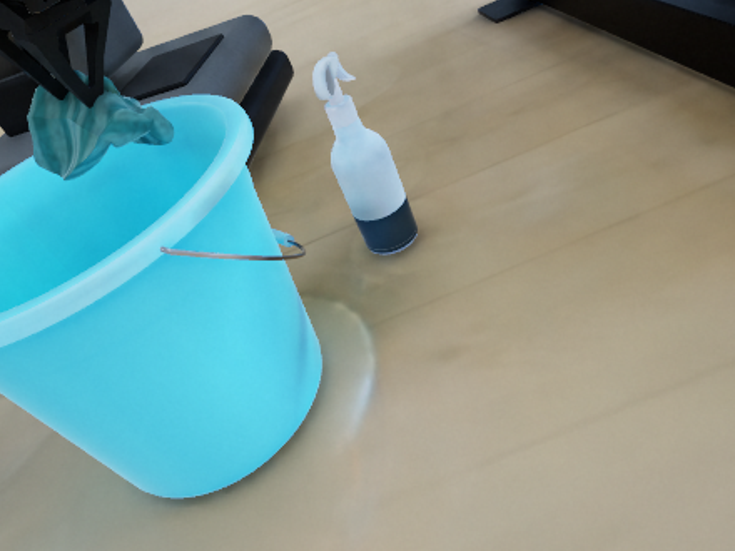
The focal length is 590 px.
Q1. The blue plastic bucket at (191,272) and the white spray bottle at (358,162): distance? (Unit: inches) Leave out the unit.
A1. 11.0

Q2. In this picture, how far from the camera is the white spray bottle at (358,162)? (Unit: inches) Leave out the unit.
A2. 25.5

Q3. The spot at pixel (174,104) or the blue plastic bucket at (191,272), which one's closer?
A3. blue plastic bucket at (191,272)

